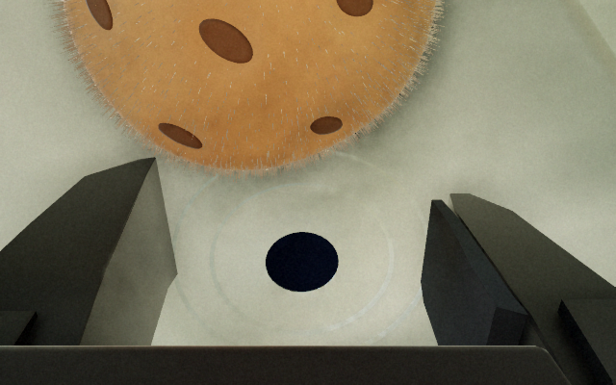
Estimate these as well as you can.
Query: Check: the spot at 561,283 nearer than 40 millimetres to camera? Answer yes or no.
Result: no
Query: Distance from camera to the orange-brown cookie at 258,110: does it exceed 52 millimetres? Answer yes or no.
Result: yes
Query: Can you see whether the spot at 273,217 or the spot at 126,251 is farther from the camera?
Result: spot at 273,217
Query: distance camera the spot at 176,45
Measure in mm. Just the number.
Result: 67
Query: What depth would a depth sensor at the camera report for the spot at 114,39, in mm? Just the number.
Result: 69
